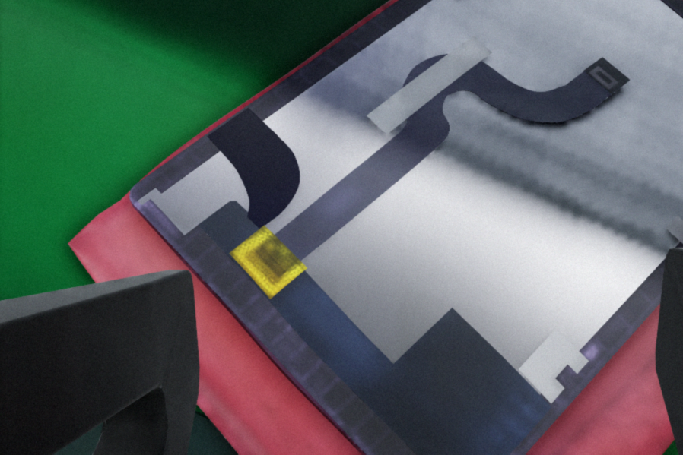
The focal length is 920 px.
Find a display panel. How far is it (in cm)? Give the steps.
Location: (383, 166)
Edge pixels: (354, 30), (630, 337)
Size in the image = √((630 − 354)² + (337 − 30)²) = 413 px
True size ≈ 15.3 cm
Distance from the camera = focal length × true size / size in the image = 920 × 15.3 / 413 = 34.1 cm
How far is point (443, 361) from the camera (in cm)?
30.0
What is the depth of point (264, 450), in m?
0.281
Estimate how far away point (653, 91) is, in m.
0.369
